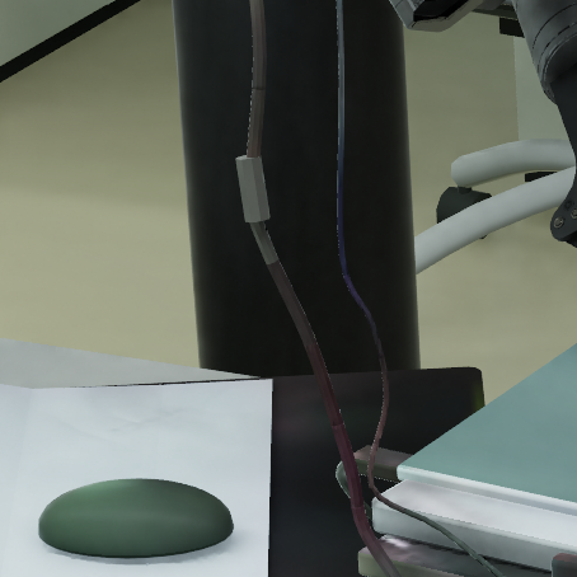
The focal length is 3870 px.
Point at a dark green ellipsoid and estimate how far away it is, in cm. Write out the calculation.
Pixel: (183, 515)
Endpoints: (38, 518), (232, 518)
Span in the image = 232 - 38 = 194 px
Actual span ~ 9.4 cm
Distance = focal length * actual span / span in the image = 3870 * 9.4 / 194 = 187.5 cm
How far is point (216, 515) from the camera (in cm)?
185.8
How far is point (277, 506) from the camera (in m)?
1.914
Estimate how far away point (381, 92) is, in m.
2.170
